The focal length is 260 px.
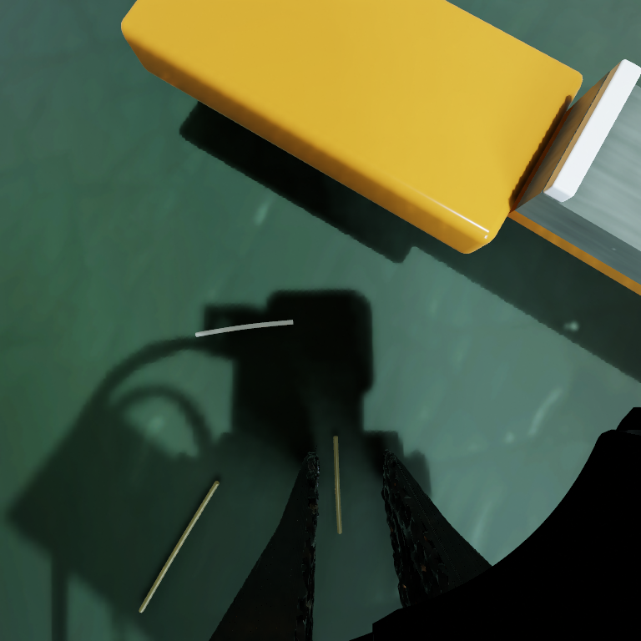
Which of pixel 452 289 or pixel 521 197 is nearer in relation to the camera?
pixel 521 197

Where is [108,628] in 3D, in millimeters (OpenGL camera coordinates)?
(-84, -123, -103)

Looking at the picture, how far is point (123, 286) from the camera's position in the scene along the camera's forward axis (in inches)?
4.48

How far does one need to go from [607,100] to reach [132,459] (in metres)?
0.18

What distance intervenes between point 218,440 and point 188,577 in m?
0.06

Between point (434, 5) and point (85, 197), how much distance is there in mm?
147

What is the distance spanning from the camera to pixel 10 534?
0.11m

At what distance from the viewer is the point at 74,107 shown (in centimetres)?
12.0

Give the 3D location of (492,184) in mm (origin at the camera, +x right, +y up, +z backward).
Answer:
(43, 34, -65)

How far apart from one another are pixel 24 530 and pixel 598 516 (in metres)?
0.18

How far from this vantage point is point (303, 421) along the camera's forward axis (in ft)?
0.36

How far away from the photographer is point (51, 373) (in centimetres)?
11.1

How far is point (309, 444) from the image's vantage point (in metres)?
0.11

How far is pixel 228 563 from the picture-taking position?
105 millimetres

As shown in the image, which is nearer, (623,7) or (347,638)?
(347,638)

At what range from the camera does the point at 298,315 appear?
113 millimetres

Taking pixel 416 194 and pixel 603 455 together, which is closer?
pixel 603 455
